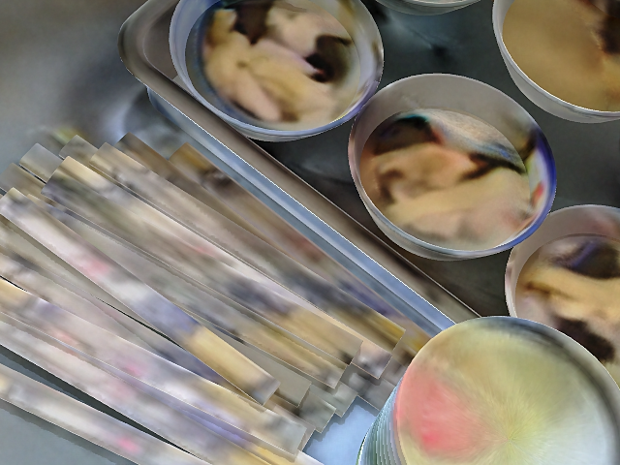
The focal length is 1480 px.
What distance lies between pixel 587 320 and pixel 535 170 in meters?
0.101

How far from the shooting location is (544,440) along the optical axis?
2.490ft

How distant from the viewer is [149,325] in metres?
0.846

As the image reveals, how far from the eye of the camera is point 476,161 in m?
0.901

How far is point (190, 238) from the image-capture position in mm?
876

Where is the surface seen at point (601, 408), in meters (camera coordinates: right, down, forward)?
(0.149, 0.090, 0.765)

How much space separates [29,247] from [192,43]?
16.6cm

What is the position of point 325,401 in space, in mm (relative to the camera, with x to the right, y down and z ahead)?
(9, 97, 848)

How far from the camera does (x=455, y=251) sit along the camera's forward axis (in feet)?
2.784

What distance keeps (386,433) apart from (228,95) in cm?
25.0

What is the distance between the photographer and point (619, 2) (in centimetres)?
97.2

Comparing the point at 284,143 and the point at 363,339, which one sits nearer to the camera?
the point at 363,339

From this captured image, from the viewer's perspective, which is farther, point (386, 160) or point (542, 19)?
point (542, 19)

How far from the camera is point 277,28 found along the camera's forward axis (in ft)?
3.021

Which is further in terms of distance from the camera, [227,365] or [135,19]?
[135,19]

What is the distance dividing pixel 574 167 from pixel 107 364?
33.7cm

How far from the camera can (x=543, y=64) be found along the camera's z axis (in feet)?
3.115
